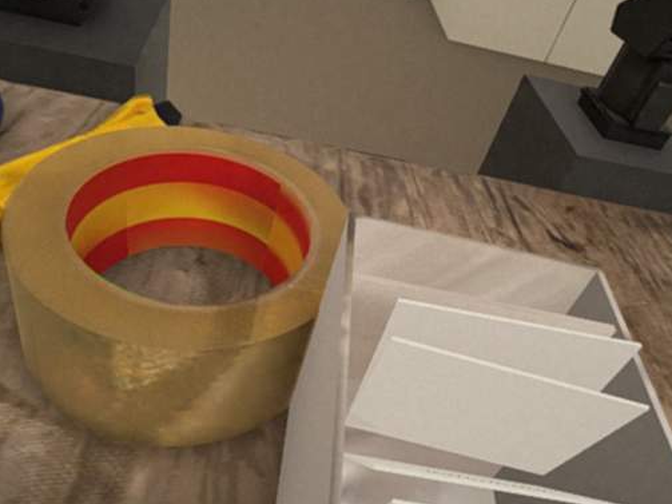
From the camera, how far is the spot at (607, 348)?
~12.2 centimetres
What distance is the clear packing tape roll at pixel (185, 376) from the camera at?
~16.5 centimetres
Given the spot at (540, 143) and the spot at (213, 314), return the one closer to the camera.
The spot at (213, 314)
Find the distance between the spot at (384, 252) and the camera.
~16.1 centimetres
Along the viewing direction, how far away is the spot at (321, 480)?
~10.8 centimetres
what depth is the spot at (555, 330) at
~11.9 centimetres
Range to the spot at (142, 222)?
~23.8 centimetres
